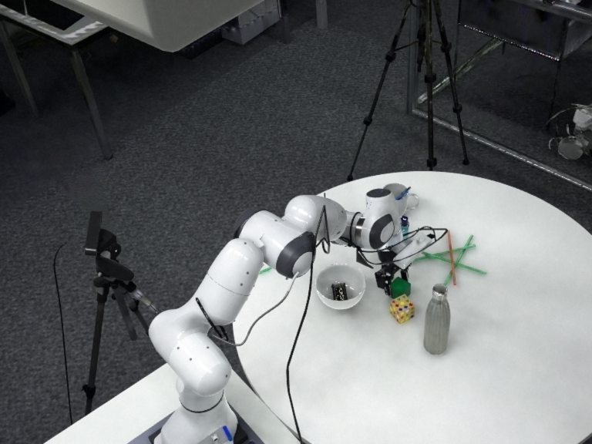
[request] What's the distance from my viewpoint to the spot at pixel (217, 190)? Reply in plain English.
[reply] The depth is 3.82 m.
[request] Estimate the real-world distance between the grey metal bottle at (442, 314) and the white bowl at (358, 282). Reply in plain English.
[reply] 0.36 m or so.
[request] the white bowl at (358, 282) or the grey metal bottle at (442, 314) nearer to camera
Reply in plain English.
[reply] The grey metal bottle.
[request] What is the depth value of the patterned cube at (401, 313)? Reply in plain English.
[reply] Approximately 2.14 m.
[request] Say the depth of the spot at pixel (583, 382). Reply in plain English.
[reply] Around 1.98 m.
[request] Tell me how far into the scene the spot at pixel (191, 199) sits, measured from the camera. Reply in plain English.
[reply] Looks like 3.79 m.
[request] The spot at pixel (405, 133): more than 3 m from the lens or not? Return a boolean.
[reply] true
